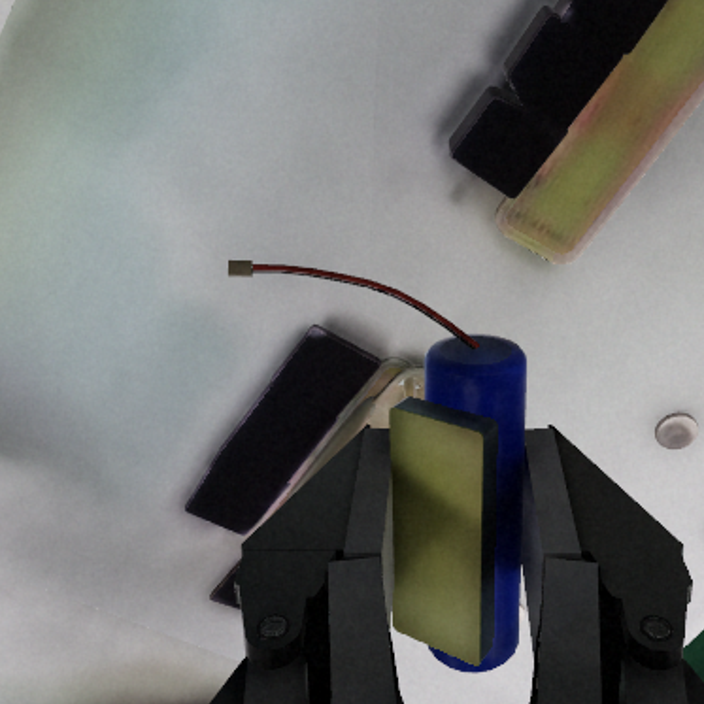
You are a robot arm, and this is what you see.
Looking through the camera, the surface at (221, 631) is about 34.9 centimeters away.
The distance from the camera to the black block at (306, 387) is 28.1 centimeters.
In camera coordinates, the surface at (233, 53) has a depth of 22.3 centimeters.
